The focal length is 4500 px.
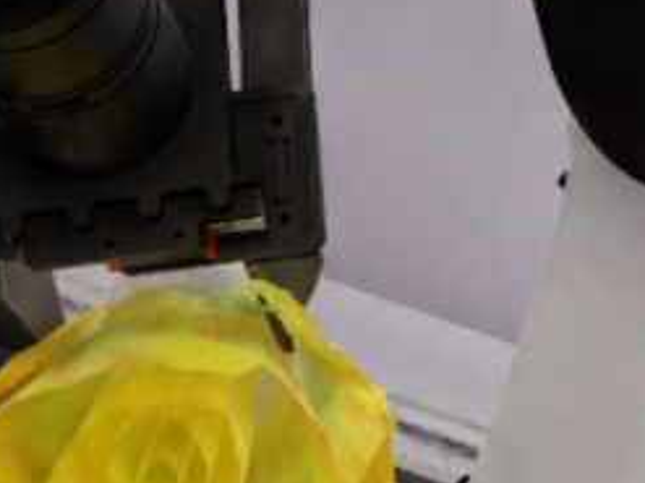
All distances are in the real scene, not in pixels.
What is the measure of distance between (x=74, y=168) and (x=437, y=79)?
0.279 m

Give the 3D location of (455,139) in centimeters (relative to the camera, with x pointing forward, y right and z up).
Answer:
(151.8, 4.5, 3.4)

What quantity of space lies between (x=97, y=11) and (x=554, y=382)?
0.203 metres

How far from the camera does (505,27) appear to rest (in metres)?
1.483

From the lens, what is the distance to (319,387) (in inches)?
51.61

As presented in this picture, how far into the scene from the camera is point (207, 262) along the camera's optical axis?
1266 mm

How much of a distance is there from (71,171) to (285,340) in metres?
0.104

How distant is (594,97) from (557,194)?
0.552 meters

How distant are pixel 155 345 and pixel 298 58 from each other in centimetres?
9.8

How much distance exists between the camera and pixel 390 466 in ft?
4.108

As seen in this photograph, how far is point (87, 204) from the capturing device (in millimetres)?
1259

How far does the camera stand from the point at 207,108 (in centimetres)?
126.3

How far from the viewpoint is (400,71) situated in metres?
1.517

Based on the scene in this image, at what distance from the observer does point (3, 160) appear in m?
1.269

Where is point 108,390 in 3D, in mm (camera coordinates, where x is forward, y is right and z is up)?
(1293, -61, -43)

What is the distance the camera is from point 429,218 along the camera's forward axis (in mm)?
1540

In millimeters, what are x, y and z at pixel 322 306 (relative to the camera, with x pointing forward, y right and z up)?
(1573, 0, -23)
